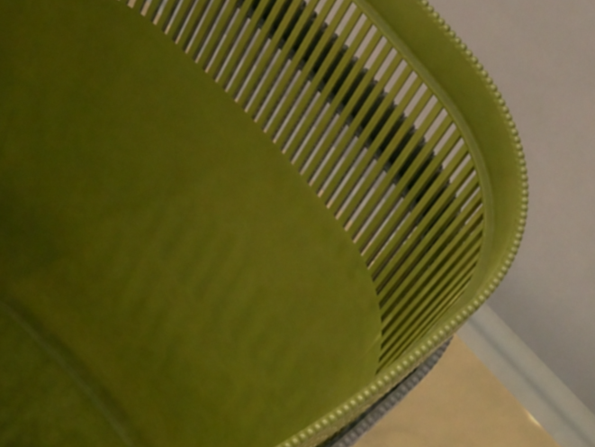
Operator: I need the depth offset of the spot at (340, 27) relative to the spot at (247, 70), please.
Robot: The depth of the spot at (340, 27) exceeds that of the spot at (247, 70) by 12.1 in.
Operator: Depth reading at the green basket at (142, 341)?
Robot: The green basket at (142, 341) appears at a camera distance of 33.2 in.
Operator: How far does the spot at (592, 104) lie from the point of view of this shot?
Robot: In camera coordinates, the spot at (592, 104) has a depth of 37.0 in.
